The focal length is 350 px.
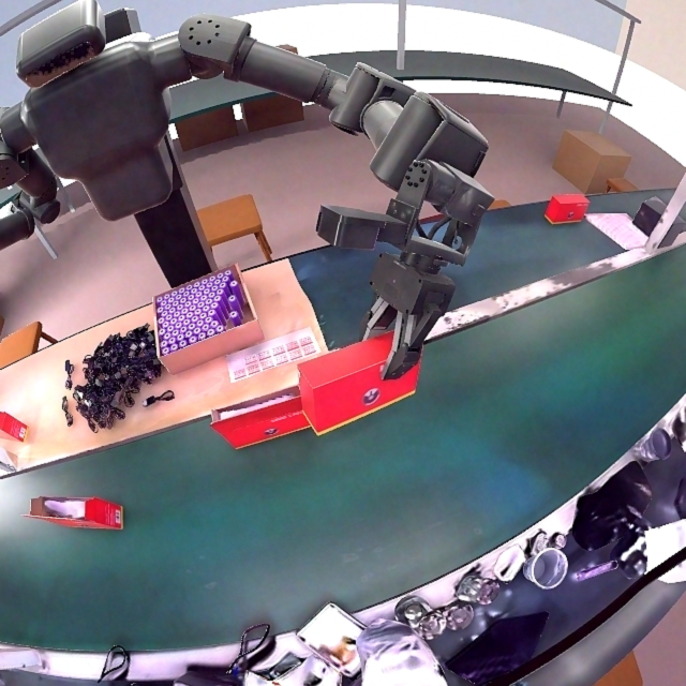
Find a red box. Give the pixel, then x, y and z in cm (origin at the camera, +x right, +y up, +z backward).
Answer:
[357, 388], at (1.7, -5.2, -39.8)

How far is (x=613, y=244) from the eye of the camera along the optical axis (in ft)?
2.883

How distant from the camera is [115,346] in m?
0.677

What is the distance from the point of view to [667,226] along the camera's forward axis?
746mm

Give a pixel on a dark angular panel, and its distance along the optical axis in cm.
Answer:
(475, 661), 35.1 cm

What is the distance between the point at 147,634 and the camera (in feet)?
1.267

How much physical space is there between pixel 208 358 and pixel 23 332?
130.2 cm

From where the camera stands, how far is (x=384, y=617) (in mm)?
416

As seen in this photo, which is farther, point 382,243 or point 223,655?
point 382,243

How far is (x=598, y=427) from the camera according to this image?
0.569m

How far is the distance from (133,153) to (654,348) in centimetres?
126.5

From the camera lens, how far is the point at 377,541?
1.616 feet

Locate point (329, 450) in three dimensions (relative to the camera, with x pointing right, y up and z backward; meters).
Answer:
(-0.023, -0.184, -0.582)

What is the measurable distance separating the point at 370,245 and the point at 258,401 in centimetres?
35.7

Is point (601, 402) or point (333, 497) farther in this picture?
point (601, 402)

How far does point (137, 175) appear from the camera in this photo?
55.4cm

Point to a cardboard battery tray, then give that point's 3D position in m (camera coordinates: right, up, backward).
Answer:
(255, 334), at (-0.174, 0.016, -0.686)

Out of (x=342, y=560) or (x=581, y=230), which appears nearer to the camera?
(x=342, y=560)

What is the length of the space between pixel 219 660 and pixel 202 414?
0.449 meters

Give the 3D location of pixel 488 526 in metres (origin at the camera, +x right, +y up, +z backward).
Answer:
(0.240, -0.304, -0.492)

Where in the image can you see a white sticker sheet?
(287,352)
